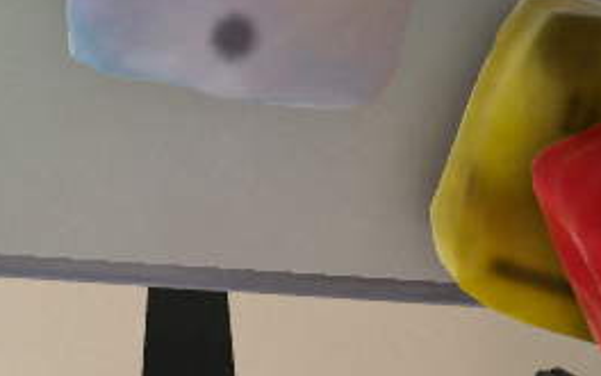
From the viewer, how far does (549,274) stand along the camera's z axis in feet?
1.233

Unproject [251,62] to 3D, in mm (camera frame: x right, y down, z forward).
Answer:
(-15, -37, 342)

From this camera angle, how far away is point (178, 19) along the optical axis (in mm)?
335

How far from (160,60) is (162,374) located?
0.337 meters

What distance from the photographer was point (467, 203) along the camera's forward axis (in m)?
0.380

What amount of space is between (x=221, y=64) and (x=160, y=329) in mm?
379

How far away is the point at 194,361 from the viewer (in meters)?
0.661

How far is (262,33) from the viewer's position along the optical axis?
340 millimetres

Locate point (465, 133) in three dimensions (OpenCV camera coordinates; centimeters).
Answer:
(5.5, -1.9, 39.5)

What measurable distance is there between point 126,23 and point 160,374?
34.7 cm

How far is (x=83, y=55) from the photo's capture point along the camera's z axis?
1.124ft

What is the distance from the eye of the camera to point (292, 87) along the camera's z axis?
1.146 ft

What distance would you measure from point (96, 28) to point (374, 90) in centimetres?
8.7

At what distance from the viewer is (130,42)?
337 millimetres

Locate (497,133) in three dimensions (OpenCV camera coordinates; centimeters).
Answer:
(6.1, -1.8, 36.9)

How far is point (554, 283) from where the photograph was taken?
0.377m

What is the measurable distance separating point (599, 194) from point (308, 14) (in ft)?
0.315
